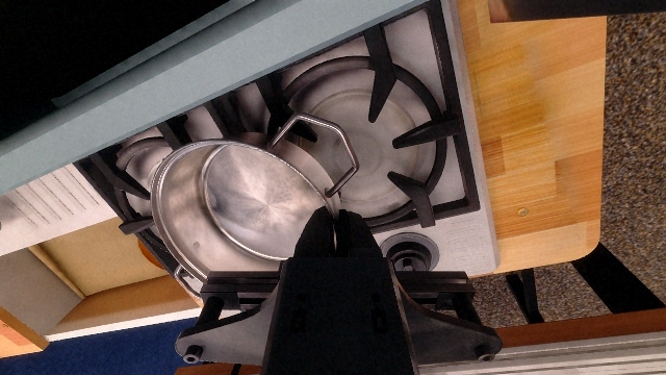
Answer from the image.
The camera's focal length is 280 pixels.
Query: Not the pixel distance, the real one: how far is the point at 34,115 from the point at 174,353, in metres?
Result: 1.203 metres.
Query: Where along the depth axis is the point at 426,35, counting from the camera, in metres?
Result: 0.156 metres.
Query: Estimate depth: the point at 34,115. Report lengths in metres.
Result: 0.154 metres.
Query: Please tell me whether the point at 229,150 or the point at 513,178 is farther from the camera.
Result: The point at 513,178.
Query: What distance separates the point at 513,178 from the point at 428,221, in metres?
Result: 0.072 metres.
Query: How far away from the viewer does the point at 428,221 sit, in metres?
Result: 0.192 metres.
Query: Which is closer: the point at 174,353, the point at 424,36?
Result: The point at 424,36.
